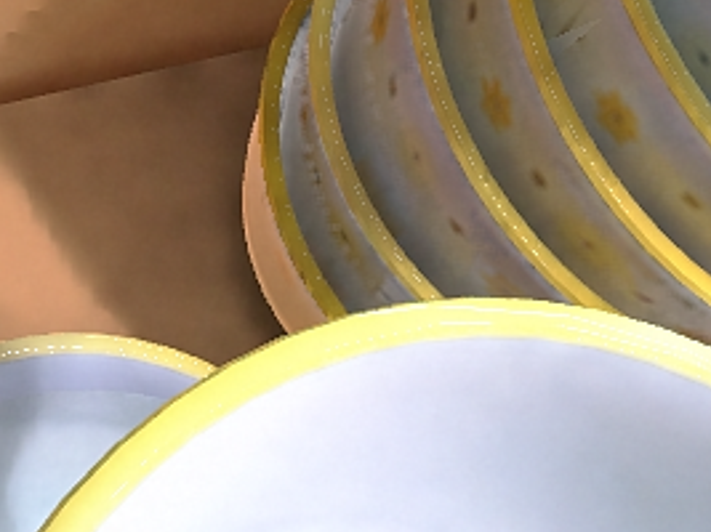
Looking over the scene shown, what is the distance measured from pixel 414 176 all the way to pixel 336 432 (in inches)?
4.20

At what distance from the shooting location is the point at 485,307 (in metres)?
0.149

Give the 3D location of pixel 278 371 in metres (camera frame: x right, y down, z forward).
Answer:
(-0.007, 0.010, 0.139)

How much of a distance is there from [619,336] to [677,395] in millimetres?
11

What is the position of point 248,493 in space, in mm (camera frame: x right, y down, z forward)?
(-12, 26, 171)

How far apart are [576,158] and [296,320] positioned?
0.100 metres

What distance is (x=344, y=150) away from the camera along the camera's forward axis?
27.2 cm

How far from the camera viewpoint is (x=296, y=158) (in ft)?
0.969

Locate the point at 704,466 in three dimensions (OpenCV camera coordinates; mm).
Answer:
(37, 22, 168)

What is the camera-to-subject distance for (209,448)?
142 millimetres

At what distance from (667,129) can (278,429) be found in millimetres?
96

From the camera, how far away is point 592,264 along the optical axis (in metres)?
0.251

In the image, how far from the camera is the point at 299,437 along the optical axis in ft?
0.522

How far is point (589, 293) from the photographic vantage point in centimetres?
25.2

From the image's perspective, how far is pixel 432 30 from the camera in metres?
0.253

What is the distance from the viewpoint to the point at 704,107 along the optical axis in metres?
0.218
